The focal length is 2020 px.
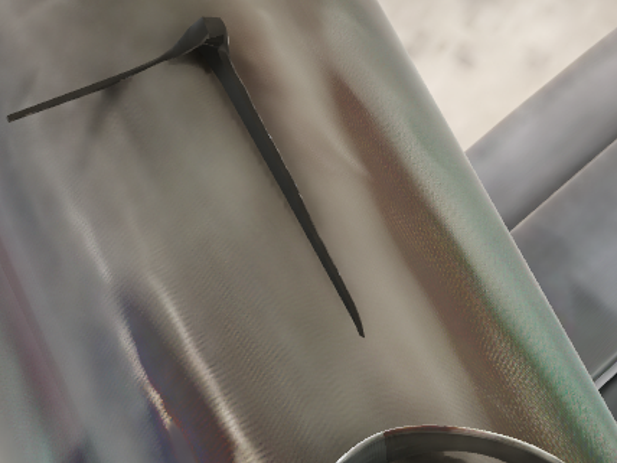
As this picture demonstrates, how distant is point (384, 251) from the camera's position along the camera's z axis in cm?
47.8

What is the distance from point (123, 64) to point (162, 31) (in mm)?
13

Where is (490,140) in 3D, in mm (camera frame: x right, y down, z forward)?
(123, -61, 1361)

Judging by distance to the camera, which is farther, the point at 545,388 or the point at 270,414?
the point at 545,388

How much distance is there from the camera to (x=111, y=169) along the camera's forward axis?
18.82 inches

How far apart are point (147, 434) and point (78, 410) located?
2.0 centimetres

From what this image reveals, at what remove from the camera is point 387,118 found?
506 millimetres

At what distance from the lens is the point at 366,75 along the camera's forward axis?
51.1 centimetres

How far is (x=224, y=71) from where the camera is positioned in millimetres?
483

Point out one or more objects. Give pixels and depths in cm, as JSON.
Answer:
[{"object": "dark angled strip", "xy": [203, 29], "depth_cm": 47.8}]

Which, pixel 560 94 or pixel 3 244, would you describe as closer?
pixel 3 244

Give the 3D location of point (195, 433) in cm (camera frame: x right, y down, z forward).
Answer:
(-2.6, 4.6, 46.0)

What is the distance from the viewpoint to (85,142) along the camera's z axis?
1.579 ft

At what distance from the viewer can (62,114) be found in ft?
1.589

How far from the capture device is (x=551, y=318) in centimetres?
51.2

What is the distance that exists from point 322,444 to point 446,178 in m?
0.089

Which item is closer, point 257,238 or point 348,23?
point 257,238

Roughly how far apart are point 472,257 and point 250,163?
0.203ft
